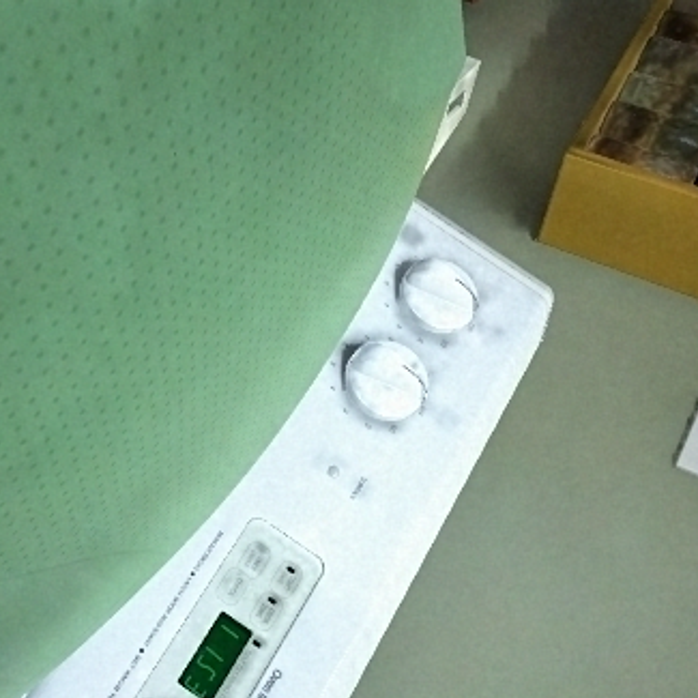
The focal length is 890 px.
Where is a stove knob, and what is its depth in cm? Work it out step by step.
Position in the image: (376, 370)
Endpoints: (356, 350), (416, 409)
Size in the image = sqrt((416 - 356)^2 + (409 - 350)^2) = 84 px
Actual size: about 5.1 cm
Depth = focal length * actual size / size in the image = 890 * 5.1 / 84 = 54.0 cm
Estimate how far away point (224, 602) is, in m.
0.476
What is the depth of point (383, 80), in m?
0.155
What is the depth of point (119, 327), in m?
0.123
